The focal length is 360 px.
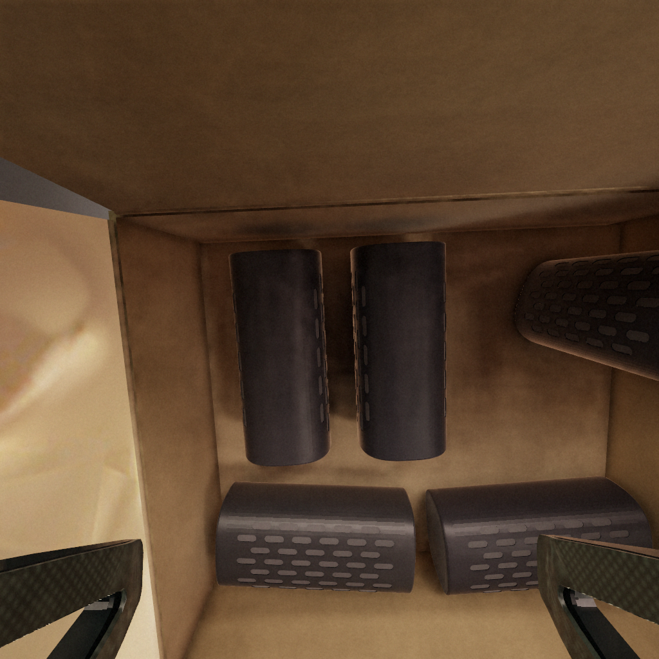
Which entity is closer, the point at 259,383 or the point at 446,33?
the point at 446,33

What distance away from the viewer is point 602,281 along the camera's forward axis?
0.292 m

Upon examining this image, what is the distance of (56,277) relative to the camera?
0.726 feet

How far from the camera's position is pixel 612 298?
27.5cm

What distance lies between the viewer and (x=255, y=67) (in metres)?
0.117

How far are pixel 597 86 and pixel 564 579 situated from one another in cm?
16.3

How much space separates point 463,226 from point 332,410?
0.839 feet

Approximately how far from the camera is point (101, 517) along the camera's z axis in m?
0.251

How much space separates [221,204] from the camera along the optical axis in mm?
252

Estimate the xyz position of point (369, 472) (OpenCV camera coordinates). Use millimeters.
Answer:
(50, 176, 446)

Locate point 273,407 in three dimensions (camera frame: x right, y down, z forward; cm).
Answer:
(-5.2, 7.2, 33.6)

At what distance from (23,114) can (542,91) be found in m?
0.198

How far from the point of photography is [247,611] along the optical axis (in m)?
0.388

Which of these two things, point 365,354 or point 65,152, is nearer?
point 65,152

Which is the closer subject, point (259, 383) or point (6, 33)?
point (6, 33)

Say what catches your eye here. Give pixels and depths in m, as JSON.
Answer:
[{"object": "boxed speaker", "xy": [293, 339], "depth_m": 0.329}]

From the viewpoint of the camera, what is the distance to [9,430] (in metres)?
0.196
